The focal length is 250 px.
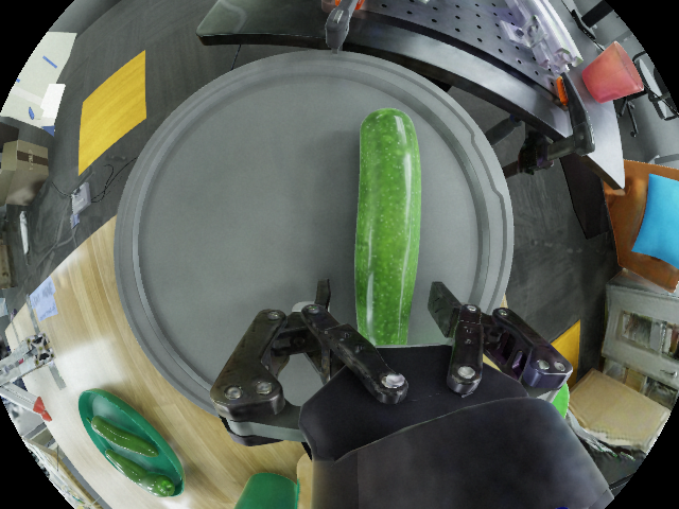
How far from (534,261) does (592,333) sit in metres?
0.891

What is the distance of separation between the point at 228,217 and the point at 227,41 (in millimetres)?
197

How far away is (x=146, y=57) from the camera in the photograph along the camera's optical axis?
85.3 centimetres

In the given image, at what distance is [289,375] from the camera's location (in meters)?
0.187

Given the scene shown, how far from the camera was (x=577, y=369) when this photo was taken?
103.0 centimetres

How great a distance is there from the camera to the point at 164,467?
189 mm

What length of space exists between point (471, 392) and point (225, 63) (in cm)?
139.2

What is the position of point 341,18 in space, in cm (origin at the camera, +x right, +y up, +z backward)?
(0.1, 17.4, -12.9)

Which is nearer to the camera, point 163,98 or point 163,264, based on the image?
point 163,264

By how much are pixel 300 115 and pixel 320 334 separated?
164mm

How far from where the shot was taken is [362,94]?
178mm

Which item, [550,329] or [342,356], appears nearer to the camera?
[342,356]

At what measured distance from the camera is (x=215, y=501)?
0.648 feet

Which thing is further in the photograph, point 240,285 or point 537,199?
point 537,199

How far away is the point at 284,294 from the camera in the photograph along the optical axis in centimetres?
18.4

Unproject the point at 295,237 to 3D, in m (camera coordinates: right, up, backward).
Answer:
(-0.032, 0.013, -0.182)

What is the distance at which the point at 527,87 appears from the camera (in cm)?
17.8
